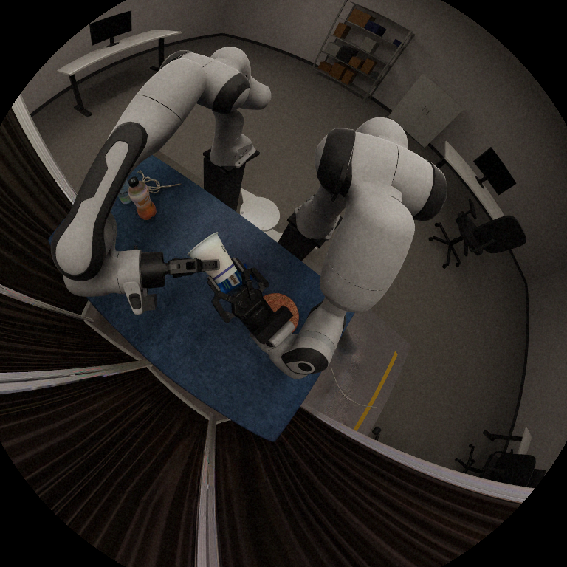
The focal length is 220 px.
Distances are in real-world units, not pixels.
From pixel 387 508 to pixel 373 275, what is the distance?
1.571ft

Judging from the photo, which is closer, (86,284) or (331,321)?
(86,284)

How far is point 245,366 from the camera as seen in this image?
671mm

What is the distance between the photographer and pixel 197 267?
15.37 inches

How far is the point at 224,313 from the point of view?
471 mm

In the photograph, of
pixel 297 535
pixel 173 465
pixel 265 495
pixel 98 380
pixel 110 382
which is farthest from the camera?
pixel 110 382

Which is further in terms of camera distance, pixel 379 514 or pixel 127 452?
pixel 127 452

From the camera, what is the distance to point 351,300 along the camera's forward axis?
0.999ft

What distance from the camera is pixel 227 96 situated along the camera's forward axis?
320mm

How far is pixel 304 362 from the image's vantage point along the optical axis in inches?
17.88

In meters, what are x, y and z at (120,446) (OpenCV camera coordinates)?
(-0.414, 0.414, 0.352)

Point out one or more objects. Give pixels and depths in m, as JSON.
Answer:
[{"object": "drink bottle", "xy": [145, 206], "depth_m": 0.629}]

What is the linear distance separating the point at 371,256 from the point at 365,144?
15.5 cm

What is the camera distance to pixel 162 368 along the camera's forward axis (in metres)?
0.594

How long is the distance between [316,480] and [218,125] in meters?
1.190

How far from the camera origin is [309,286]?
812 millimetres

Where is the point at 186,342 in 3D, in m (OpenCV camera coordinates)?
(-0.304, 0.184, 0.640)

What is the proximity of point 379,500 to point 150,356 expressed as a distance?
73.4cm
